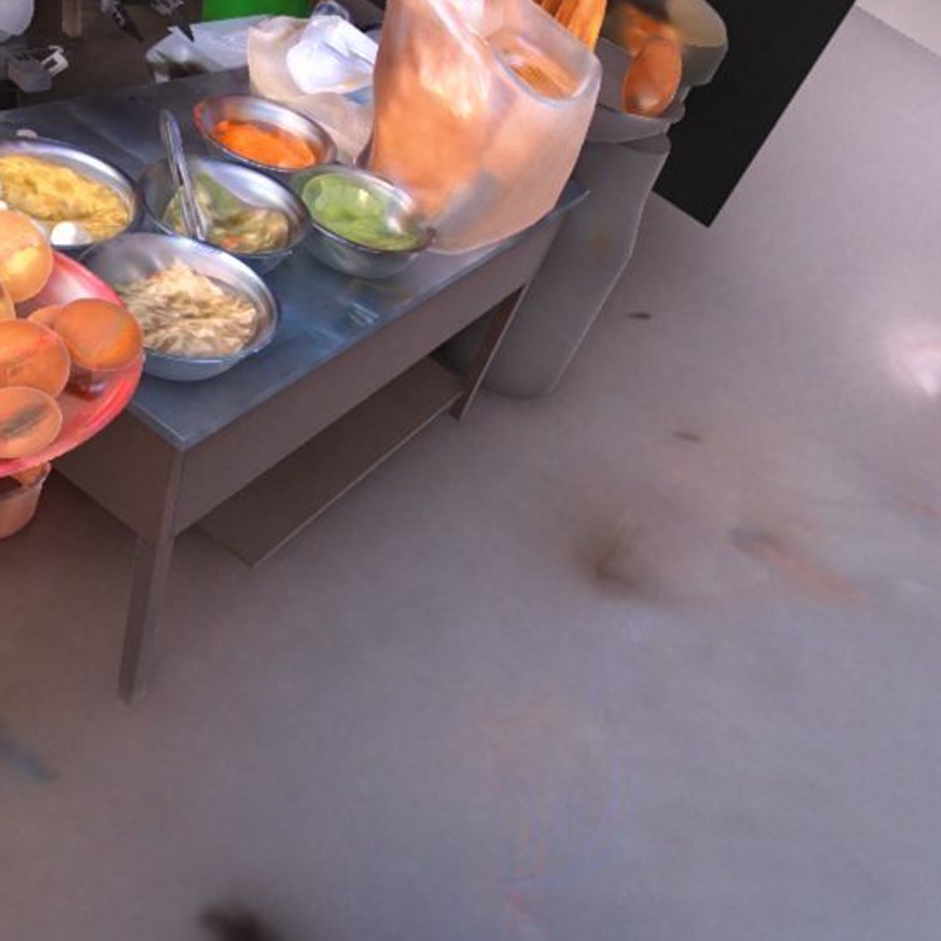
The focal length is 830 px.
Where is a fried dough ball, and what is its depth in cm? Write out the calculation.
Position in the image: (9, 409)
Edge pixels: (13, 386), (13, 457)
Apparent span = 457 - 386 = 71 px
Real span ≈ 6.2 cm
Distance = focal length · real span / apparent span = 830 · 6.2 / 71 = 72.5 cm
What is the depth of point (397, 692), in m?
1.644
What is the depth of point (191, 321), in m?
1.014
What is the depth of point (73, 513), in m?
1.631
